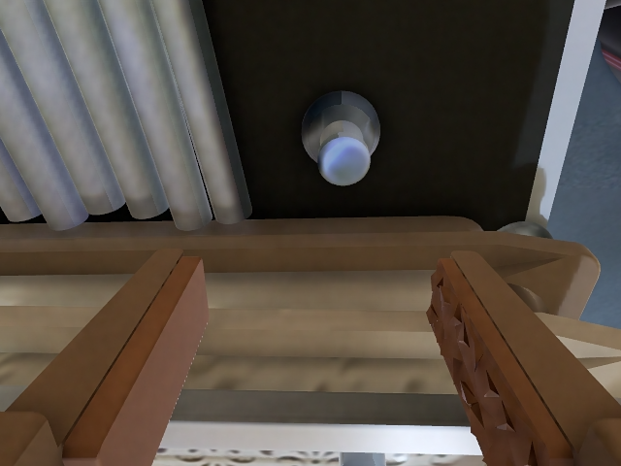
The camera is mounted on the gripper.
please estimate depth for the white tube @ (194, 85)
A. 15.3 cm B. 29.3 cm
A
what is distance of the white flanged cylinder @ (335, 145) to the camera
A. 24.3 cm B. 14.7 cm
B
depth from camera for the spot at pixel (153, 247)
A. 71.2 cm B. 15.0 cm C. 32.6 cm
B
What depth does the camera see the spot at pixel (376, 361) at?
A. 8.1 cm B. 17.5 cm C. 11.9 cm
C
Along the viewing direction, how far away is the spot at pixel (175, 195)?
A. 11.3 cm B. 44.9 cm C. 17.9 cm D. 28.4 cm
C
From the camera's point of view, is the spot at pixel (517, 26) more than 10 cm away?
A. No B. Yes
B
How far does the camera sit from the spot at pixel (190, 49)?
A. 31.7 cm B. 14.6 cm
B
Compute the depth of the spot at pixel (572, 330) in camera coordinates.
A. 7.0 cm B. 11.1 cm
B
